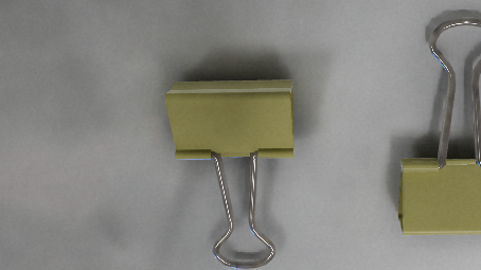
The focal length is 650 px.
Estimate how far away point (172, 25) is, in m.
0.14
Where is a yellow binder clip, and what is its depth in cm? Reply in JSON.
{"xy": [428, 189], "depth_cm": 14.0}
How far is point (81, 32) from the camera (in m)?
0.14
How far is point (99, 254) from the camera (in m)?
0.16
